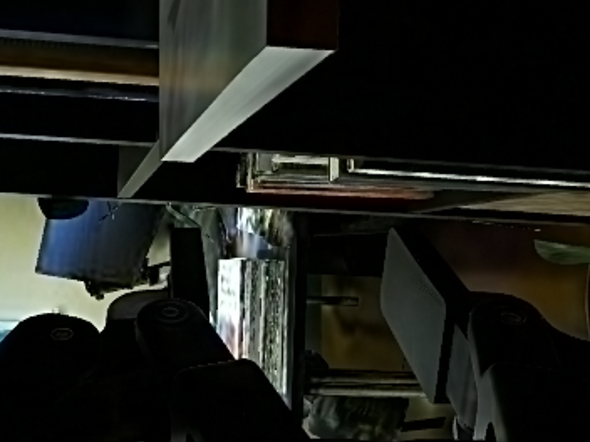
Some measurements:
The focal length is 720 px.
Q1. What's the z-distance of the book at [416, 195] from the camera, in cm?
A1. 84.0

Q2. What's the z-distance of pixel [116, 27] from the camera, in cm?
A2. 34.8

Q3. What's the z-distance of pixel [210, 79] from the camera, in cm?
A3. 20.7

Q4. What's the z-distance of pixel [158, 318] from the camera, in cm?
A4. 11.7

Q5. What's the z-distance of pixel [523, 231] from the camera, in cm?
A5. 196.1

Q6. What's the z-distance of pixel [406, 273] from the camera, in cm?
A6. 15.7

